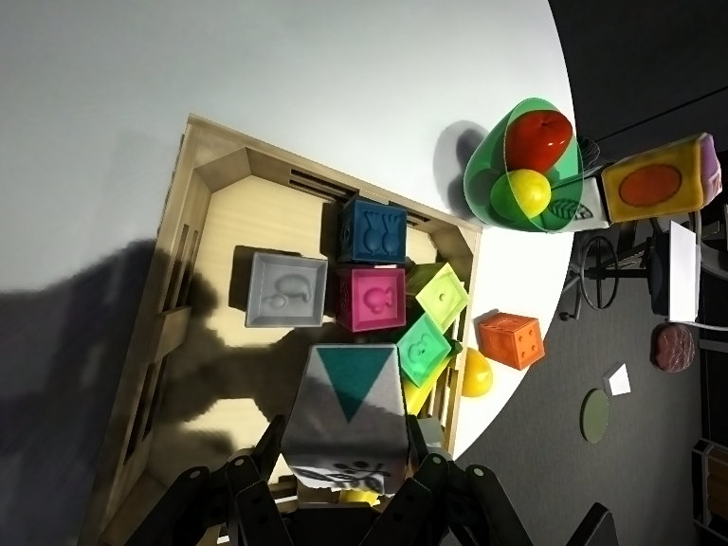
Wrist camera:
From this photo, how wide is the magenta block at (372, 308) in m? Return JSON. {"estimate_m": 0.073}
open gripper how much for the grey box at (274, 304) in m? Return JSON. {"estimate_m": 0.054}
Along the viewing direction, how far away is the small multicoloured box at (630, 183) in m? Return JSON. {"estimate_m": 0.280}
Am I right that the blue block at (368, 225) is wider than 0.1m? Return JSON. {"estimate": false}
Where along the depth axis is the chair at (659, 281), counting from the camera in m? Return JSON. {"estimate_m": 1.079}
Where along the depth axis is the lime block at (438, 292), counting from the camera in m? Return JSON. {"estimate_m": 0.220}
